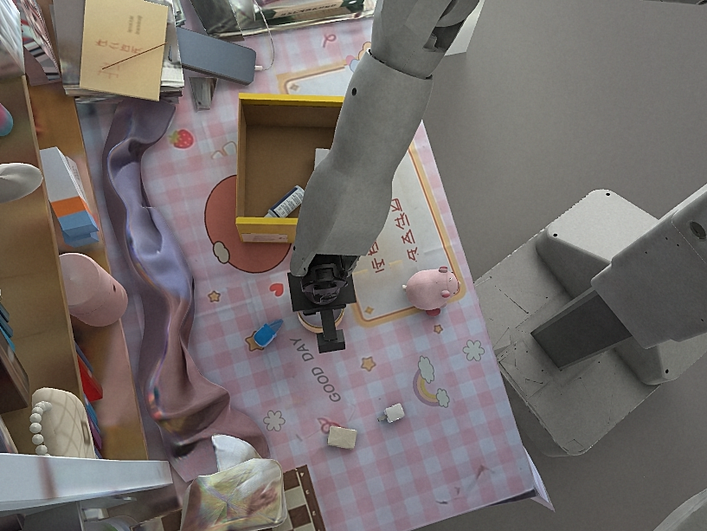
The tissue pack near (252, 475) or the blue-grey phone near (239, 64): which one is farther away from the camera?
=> the blue-grey phone
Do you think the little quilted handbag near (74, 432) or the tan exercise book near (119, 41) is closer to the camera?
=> The little quilted handbag, it seems.
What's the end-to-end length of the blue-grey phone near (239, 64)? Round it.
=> Best guess, 14 cm.
